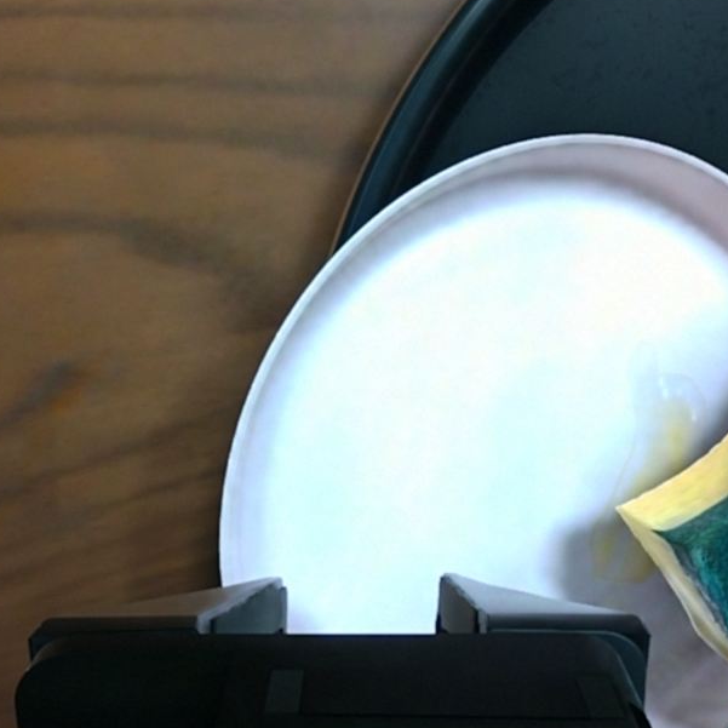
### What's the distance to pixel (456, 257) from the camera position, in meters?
0.25 m

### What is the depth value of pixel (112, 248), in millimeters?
253 mm

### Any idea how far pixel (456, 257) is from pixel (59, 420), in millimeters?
111 mm

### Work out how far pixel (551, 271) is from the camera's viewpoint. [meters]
0.26 m

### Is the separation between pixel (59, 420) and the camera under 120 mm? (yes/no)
no

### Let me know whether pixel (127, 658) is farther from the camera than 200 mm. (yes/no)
no

